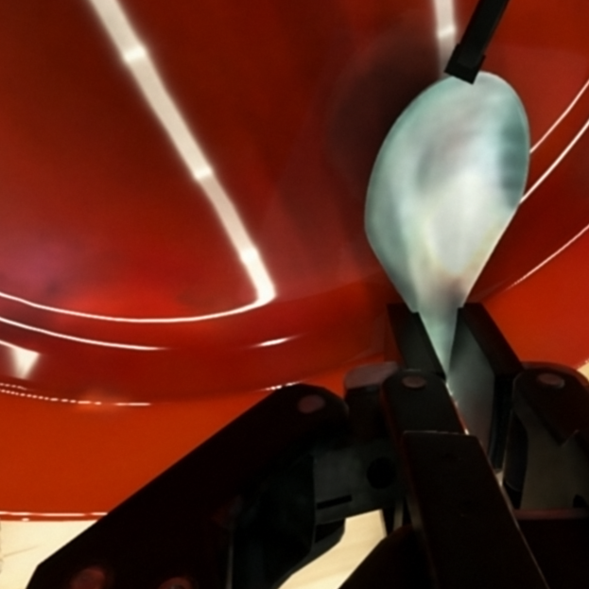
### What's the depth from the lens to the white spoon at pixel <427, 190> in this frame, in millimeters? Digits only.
147

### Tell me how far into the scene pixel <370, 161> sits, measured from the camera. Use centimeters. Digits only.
14.9

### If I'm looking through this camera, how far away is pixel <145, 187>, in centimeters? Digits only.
13.8

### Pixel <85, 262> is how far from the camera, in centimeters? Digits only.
14.9

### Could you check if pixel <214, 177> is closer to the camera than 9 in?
Yep

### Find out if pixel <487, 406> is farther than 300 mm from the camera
Nope

